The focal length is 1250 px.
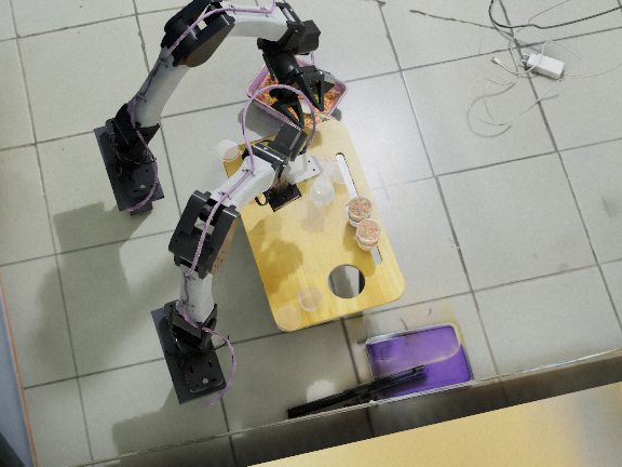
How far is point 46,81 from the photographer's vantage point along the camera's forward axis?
305.6 centimetres

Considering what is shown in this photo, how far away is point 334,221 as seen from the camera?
2.697m

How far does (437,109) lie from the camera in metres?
3.072

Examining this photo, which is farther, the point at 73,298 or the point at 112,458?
the point at 73,298

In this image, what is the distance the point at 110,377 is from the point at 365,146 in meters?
0.827

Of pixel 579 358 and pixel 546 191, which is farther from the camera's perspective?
pixel 546 191

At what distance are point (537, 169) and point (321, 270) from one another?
2.236 ft

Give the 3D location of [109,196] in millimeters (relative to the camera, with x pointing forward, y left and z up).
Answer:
(2940, 477, 88)

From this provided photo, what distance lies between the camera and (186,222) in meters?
2.204

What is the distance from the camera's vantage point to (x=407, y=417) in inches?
108.58

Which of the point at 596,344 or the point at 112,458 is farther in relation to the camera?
the point at 596,344

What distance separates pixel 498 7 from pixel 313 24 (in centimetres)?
70.5

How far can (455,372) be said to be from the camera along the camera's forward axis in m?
2.798

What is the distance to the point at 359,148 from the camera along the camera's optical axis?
9.907 ft

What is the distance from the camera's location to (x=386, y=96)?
10.106 feet

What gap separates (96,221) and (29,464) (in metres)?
0.609

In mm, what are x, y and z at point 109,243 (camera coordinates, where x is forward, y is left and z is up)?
(2892, 469, -24)
